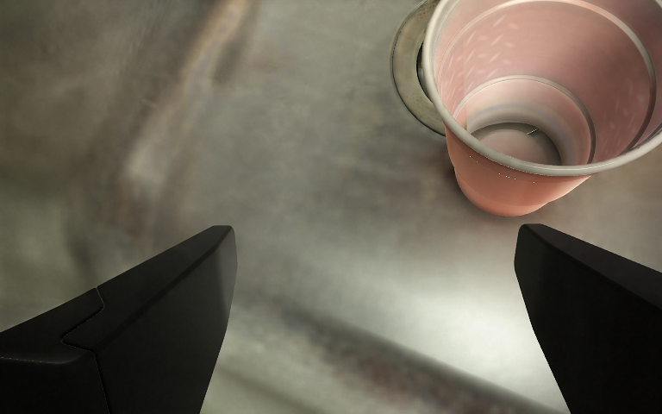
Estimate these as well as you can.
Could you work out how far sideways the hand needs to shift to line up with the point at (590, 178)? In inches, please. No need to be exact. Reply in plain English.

The lateral move that lines the hand up with the point at (590, 178) is 5 inches right.

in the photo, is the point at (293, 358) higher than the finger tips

No.

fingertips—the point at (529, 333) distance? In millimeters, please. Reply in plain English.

The Euclidean distance from the gripper fingertips to the point at (529, 333) is 203 millimeters.

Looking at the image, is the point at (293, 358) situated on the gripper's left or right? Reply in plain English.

Relative to the end effector, the point at (293, 358) falls on the left.

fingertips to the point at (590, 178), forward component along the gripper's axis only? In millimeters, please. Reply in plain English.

In the gripper's forward direction, the gap from the tips to the point at (590, 178) measures 180 millimeters.

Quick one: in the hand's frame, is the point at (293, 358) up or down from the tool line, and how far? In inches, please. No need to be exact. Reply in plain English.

The up/down move of the end effector in its own frame that lines it up with the point at (293, 358) is 6 inches down.

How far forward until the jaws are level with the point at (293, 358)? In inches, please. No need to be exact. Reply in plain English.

The gripper's remaining advance to be level with the point at (293, 358) is 5 inches.

